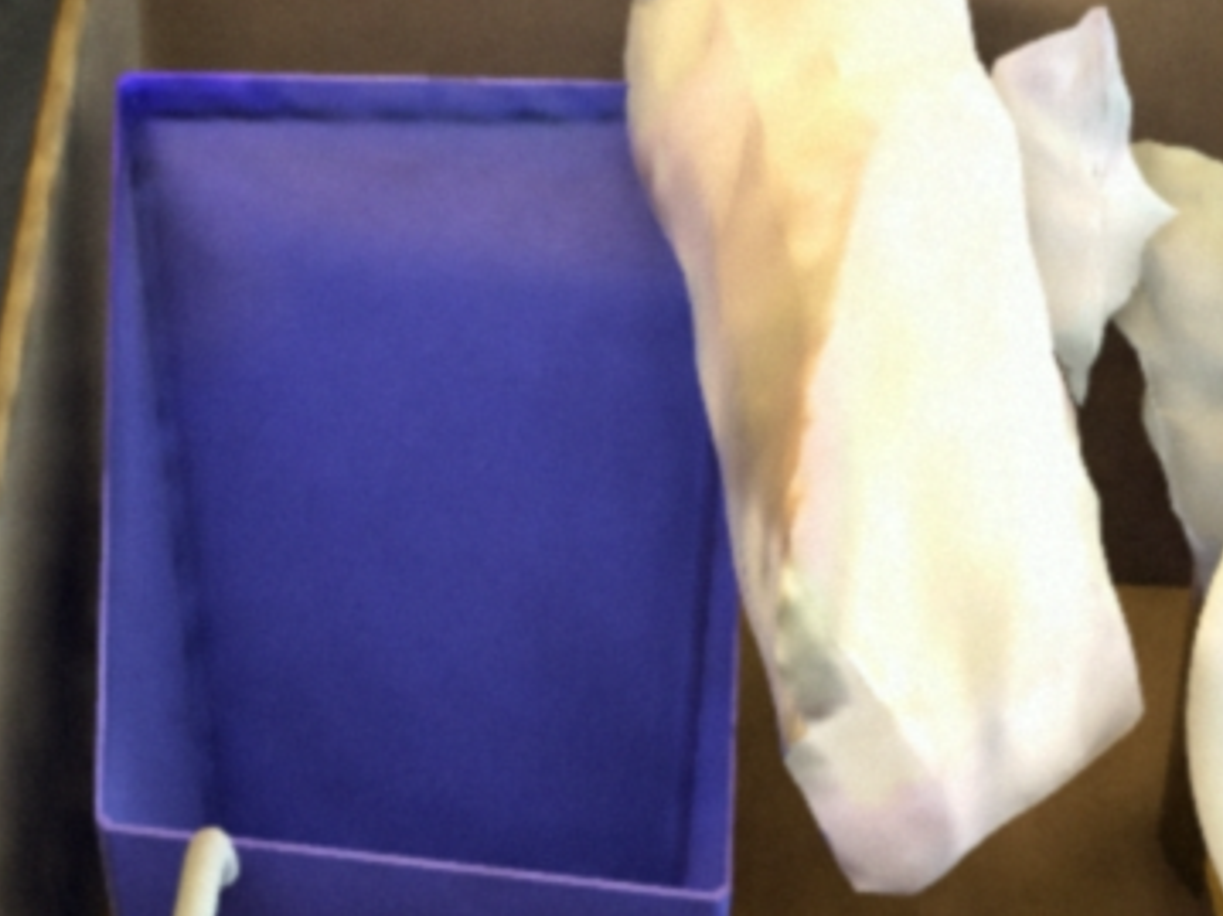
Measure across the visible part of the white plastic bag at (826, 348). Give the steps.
Actual size ≈ 7.6 cm
Opposite edges: (698, 380), (1042, 295)
Size in pixels = sqrt((1042 - 698)^2 + (380 - 295)^2) = 354 px
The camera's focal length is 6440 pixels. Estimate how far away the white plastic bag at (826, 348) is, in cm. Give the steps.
Distance from the camera = focal length * actual size / size in pixels = 6440 * 7.6 / 354 = 138.3 cm
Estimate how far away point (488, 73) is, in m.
1.60
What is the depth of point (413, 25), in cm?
159.0
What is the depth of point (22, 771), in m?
1.44
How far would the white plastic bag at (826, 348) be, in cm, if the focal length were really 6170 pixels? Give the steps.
Distance from the camera = focal length * actual size / size in pixels = 6170 * 7.6 / 354 = 132.5 cm
